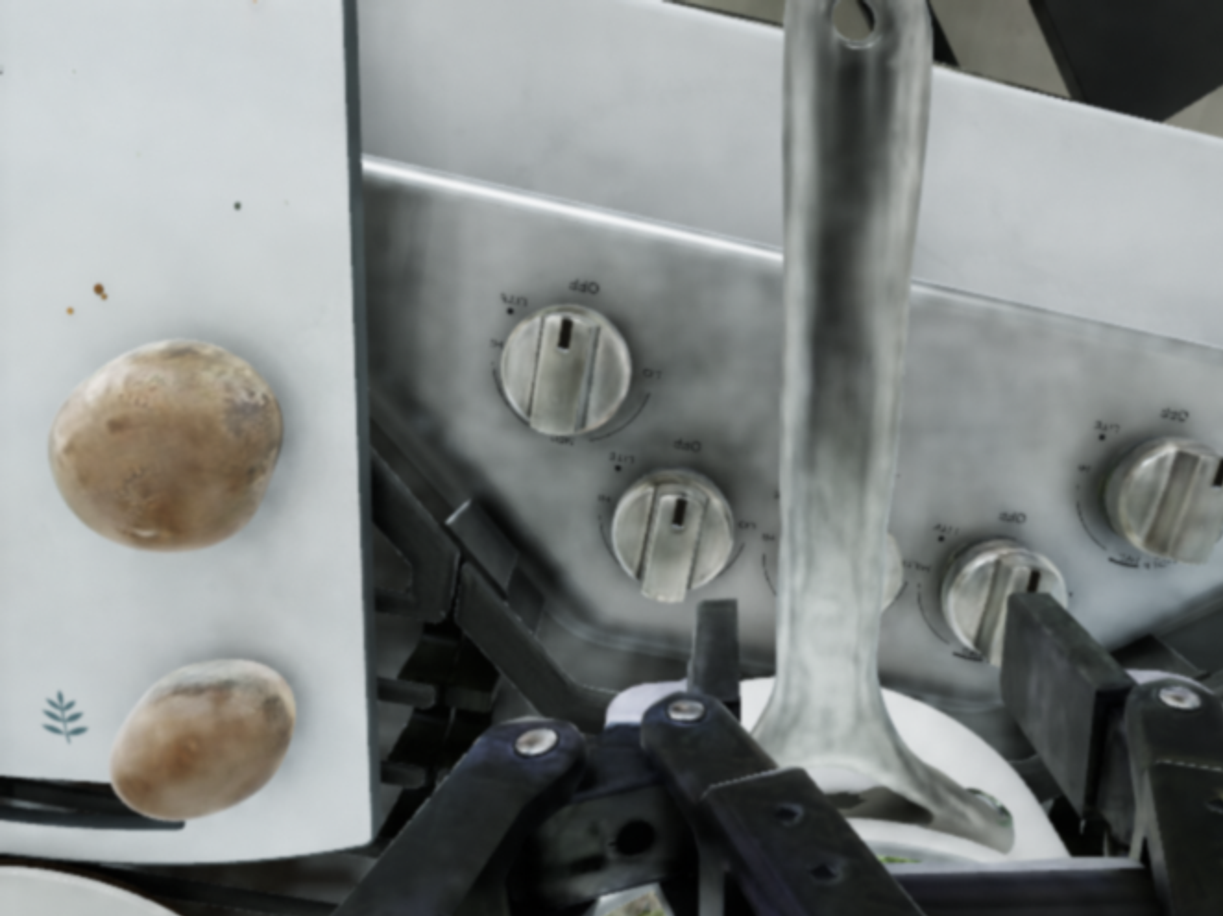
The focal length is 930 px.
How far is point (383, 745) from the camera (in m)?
0.418
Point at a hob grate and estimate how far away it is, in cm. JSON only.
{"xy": [398, 518], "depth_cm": 31.4}
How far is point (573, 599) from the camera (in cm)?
36.0
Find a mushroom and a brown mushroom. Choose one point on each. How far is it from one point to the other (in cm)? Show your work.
Mushroom: at (193, 721), depth ≈ 28.4 cm
Brown mushroom: at (141, 434), depth ≈ 24.7 cm
Offset in the image plane ≈ 8.4 cm
Depth offset = 28.4 − 24.7 = 3.7 cm
Distance = √(offset in the image plane² + depth offset²) = √(8.4² + 3.7²) = 9.2 cm
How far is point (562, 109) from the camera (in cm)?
31.5
